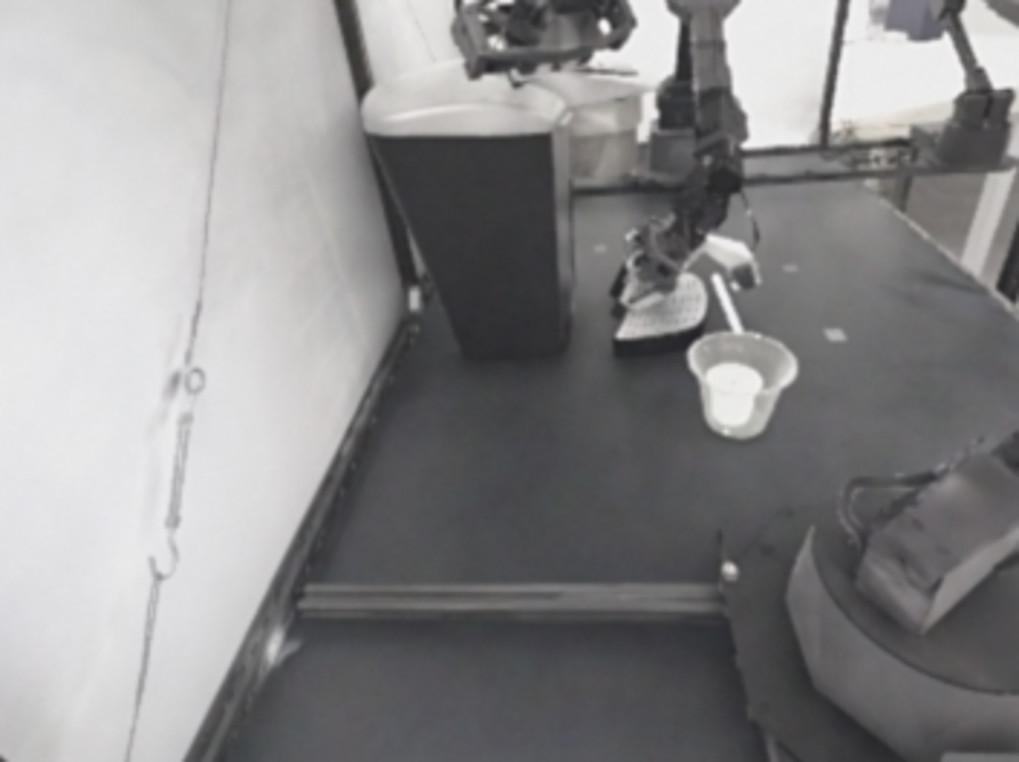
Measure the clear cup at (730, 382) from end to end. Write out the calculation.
Real size ≈ 10.1 cm
Edges: (707, 420), (760, 334)
Size in pixels = √((760 - 707)² + (420 - 334)²) = 101 px
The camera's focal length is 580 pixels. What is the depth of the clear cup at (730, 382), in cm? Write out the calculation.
Distance = focal length × real size / size in pixels = 580 × 10.1 / 101 = 58.0 cm
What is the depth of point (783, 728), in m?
0.318
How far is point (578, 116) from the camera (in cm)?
60.0
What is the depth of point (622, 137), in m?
0.622
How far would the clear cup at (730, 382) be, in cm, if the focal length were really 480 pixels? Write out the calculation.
Distance = focal length × real size / size in pixels = 480 × 10.1 / 101 = 48.0 cm
